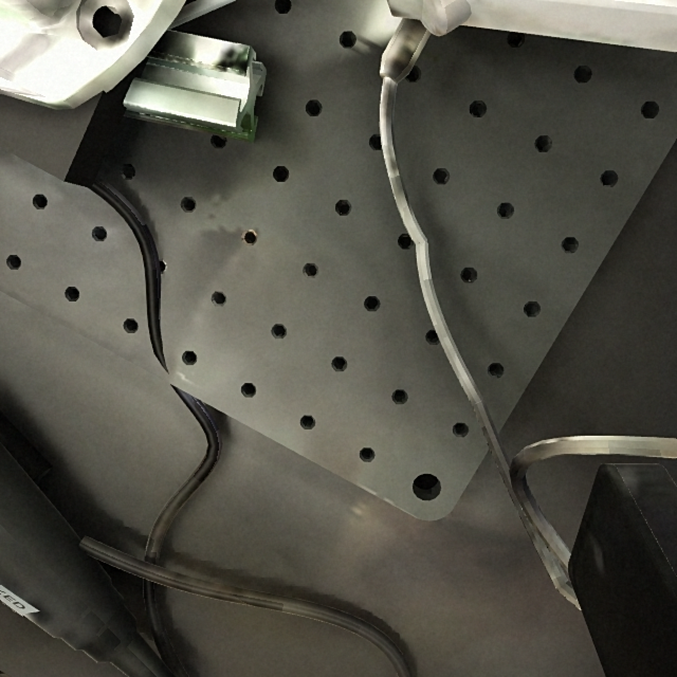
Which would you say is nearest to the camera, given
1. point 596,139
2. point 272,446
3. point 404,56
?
point 404,56

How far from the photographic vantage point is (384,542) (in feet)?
0.79

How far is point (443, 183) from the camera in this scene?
0.683 ft

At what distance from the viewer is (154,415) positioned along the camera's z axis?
24.1 cm

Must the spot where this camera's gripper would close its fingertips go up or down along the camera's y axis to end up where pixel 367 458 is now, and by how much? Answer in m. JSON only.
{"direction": "down", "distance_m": 0.029}

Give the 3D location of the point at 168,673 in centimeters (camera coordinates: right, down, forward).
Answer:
(-6.8, 13.5, 23.8)

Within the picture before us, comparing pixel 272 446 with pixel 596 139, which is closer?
pixel 596 139

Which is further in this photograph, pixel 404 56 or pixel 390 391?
pixel 390 391

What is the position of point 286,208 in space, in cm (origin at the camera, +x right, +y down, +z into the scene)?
(-1.9, -4.7, 21.3)

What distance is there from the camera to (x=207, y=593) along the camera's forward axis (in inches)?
9.26

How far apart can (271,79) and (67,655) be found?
0.832 ft

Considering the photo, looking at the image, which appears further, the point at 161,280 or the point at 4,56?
the point at 161,280

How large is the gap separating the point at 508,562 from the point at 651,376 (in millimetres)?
91

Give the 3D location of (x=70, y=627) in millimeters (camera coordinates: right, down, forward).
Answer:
(-101, 108, 222)

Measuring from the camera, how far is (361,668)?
24.8 centimetres

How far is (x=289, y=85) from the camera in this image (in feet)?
0.68

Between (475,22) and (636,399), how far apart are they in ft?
0.49

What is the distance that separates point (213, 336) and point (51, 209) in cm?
7.7

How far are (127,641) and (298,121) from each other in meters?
0.21

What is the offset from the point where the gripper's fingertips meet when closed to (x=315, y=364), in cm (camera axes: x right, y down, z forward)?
(0.3, -0.7, 13.2)

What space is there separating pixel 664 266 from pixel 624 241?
1.7 cm

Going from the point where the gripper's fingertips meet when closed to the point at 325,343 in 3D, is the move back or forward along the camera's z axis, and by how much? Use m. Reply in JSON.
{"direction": "forward", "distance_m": 0.131}

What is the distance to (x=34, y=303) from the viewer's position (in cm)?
22.6

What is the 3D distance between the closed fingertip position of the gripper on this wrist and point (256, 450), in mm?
156

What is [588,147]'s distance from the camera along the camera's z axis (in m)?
0.20

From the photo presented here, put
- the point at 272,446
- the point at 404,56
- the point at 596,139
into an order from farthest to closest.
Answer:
1. the point at 272,446
2. the point at 596,139
3. the point at 404,56

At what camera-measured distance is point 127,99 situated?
188mm
